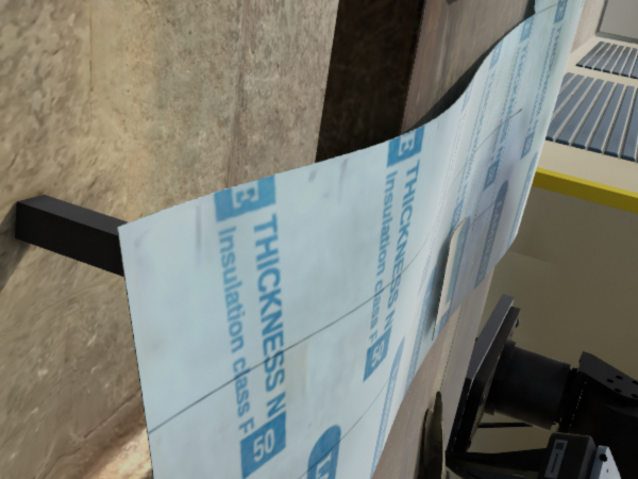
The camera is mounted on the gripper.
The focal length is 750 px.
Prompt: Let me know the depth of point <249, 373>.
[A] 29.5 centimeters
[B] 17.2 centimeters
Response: B

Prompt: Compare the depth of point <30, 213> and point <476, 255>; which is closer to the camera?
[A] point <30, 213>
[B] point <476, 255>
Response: B

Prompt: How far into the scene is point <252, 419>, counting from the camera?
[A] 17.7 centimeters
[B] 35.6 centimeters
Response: A

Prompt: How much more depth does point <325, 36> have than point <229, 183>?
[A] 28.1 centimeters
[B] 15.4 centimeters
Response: A

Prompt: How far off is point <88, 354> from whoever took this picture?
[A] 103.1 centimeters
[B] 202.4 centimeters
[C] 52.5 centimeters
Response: A

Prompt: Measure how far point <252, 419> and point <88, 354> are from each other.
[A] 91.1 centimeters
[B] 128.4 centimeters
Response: A

